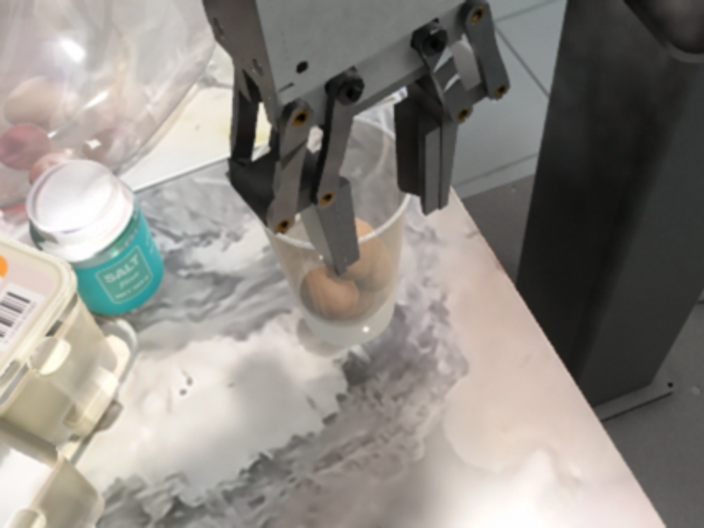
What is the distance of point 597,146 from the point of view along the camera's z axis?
62.7cm

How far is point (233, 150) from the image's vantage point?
0.979ft

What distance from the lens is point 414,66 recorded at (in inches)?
11.28

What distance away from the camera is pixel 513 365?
0.492m

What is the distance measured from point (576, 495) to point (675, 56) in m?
0.268

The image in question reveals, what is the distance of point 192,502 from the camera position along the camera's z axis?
1.515 ft

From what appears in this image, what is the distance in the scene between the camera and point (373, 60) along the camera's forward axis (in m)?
0.271

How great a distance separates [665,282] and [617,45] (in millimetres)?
277

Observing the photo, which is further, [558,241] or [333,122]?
[558,241]

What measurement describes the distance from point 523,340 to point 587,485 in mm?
94

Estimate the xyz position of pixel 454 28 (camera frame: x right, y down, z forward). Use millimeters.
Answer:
(36, -82, 285)

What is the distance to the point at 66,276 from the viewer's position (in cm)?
44.2

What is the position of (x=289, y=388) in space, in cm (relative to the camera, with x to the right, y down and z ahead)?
(-3.8, 7.5, 49.5)

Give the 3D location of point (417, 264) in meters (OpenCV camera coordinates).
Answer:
(0.043, 0.001, 0.536)

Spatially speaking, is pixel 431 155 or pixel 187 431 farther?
pixel 187 431

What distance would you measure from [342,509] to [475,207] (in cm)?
75.8

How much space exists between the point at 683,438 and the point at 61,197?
2.544 feet

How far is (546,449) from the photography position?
46.3 cm

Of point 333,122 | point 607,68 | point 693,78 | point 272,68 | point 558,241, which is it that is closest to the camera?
point 272,68

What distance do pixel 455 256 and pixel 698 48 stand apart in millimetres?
195

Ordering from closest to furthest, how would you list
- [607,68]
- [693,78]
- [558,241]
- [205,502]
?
[205,502] < [693,78] < [607,68] < [558,241]

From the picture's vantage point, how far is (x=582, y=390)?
0.905 m
